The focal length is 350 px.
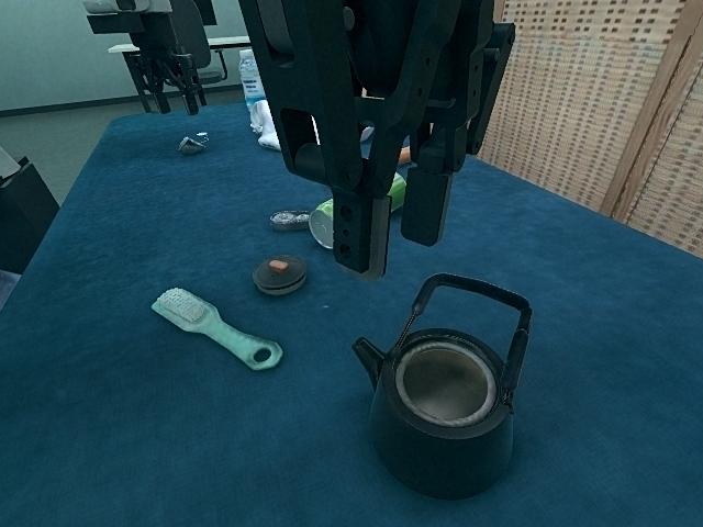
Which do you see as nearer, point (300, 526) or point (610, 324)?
point (300, 526)

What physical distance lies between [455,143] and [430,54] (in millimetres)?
51

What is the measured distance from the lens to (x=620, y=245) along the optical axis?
39.8cm

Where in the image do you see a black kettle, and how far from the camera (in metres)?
[459,388], 0.258 metres

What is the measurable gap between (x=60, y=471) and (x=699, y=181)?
916 mm

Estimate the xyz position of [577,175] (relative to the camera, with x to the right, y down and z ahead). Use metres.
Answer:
(0.534, -0.208, 0.793)

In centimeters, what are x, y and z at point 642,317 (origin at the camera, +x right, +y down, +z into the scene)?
(26.8, 5.0, 30.6)

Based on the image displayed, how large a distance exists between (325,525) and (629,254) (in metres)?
0.41

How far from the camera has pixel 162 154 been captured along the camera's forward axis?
2.559ft

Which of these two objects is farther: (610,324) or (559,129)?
(559,129)

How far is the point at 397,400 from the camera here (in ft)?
0.66

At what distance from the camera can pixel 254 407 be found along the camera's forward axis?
265 mm

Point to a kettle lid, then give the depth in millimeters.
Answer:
[293,275], 373 millimeters

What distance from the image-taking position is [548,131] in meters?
0.83

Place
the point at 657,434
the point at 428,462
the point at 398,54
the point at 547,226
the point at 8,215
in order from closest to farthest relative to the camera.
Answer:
the point at 398,54 < the point at 428,462 < the point at 657,434 < the point at 547,226 < the point at 8,215

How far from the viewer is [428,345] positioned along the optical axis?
0.777ft

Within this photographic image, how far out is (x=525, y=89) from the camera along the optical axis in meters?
0.87

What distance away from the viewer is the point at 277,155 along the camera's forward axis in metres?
0.73

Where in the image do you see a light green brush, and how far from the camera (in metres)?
(189, 306), 0.343 metres

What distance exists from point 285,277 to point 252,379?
0.12m
